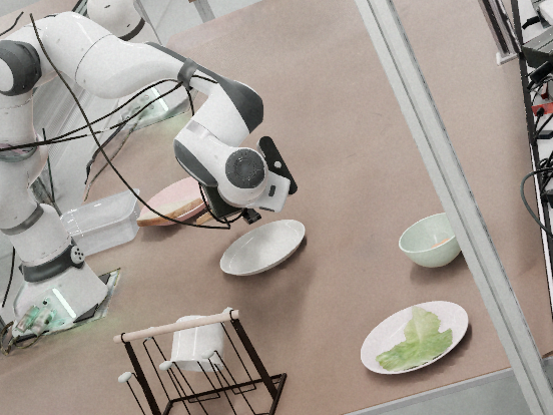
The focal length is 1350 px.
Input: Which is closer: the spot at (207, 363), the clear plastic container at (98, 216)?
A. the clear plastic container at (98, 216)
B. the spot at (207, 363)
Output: B
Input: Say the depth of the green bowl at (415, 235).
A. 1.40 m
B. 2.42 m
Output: B
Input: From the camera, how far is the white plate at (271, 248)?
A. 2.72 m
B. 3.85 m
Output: A
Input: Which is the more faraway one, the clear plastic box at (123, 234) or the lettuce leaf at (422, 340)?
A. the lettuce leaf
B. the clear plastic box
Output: B
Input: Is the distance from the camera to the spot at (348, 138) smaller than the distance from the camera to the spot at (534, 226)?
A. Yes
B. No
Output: B
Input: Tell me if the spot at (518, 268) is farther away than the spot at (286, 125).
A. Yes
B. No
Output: B
